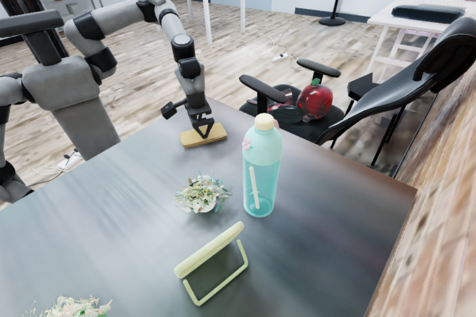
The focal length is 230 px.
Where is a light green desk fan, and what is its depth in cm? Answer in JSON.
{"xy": [204, 252], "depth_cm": 36.3}
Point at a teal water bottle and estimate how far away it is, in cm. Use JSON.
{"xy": [258, 182], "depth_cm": 47.5}
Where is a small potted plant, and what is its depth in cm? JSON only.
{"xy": [203, 199], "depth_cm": 55.2}
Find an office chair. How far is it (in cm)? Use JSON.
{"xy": [402, 86], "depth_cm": 93.8}
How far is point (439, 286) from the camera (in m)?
0.26
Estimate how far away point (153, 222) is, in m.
0.58
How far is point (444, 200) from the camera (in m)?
0.40
